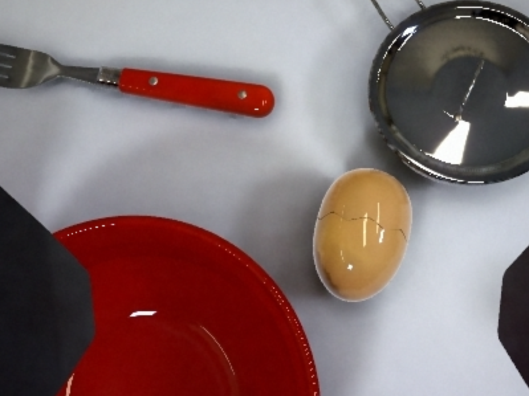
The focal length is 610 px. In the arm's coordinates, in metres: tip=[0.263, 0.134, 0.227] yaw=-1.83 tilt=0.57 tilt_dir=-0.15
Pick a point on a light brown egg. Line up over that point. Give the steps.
Light brown egg: at (348, 269)
Going straight down, the gripper lands at: (330, 346)
Error right in the image ≈ 0.009 m
Error up in the image ≈ 0.031 m
Image right, in the arm's axes = (cos(yaw), sin(yaw)) = (cos(-1.83), sin(-1.83)) = (-0.256, -0.967)
Image up, in the arm's axes = (-sin(yaw), cos(yaw)) = (0.967, -0.256)
Move = error right * image right + error up * image up = 0.009 * (-0.256, -0.967) + 0.031 * (0.967, -0.256) = (0.028, -0.017) m
Goal = tip + move = (0.263, 0.134) + (0.028, -0.017) = (0.291, 0.117) m
Distance to move = sqrt(0.028^2 + (-0.017)^2) = 0.033 m
Already lined up (within 0.02 m)? 0.033 >= 0.02, so no
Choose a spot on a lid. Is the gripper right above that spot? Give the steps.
Lid: at (489, 90)
Going straight down, the gripper lands at: (330, 346)
Error right in the image ≈ 0.081 m
Error up in the image ≈ 0.121 m
Image right, in the arm's axes = (cos(yaw), sin(yaw)) = (cos(-1.83), sin(-1.83)) = (-0.256, -0.967)
Image up, in the arm's axes = (-sin(yaw), cos(yaw)) = (0.967, -0.256)
Move = error right * image right + error up * image up = 0.081 * (-0.256, -0.967) + 0.121 * (0.967, -0.256) = (0.096, -0.109) m
Goal = tip + move = (0.263, 0.134) + (0.096, -0.109) = (0.359, 0.025) m
Distance to move = sqrt(0.096^2 + (-0.109)^2) = 0.145 m
Lined up (within 0.02 m)? 0.145 >= 0.02, so no
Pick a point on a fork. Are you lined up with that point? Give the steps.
Fork: at (182, 89)
Going straight down, the gripper lands at: (330, 346)
Error right in the image ≈ -0.078 m
Error up in the image ≈ 0.134 m
Image right, in the arm's axes = (cos(yaw), sin(yaw)) = (cos(-1.83), sin(-1.83)) = (-0.256, -0.967)
Image up, in the arm's axes = (-sin(yaw), cos(yaw)) = (0.967, -0.256)
Move = error right * image right + error up * image up = -0.078 * (-0.256, -0.967) + 0.134 * (0.967, -0.256) = (0.150, 0.041) m
Goal = tip + move = (0.263, 0.134) + (0.150, 0.041) = (0.413, 0.175) m
Distance to move = sqrt(0.150^2 + 0.041^2) = 0.156 m
Lined up (within 0.02 m)? 0.156 >= 0.02, so no
